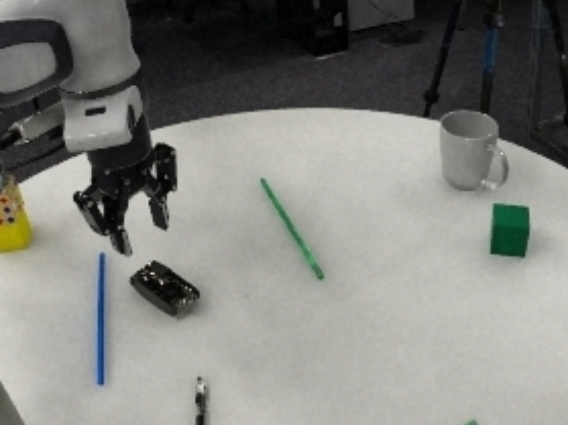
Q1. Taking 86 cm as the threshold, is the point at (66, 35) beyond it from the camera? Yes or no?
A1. no

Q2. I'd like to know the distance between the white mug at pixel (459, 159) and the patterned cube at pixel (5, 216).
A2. Just about 66.7 cm.

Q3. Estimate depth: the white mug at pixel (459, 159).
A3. It's roughly 95.0 cm from the lens.

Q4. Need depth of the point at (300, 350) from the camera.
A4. Close to 75.7 cm.

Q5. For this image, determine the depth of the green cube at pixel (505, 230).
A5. It's 84.0 cm away.

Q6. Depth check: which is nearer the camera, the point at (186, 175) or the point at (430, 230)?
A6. Looks like the point at (430, 230).

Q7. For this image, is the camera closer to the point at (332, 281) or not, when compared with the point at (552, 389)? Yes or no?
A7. no

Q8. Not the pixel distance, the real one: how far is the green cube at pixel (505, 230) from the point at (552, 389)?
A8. roughly 23.2 cm

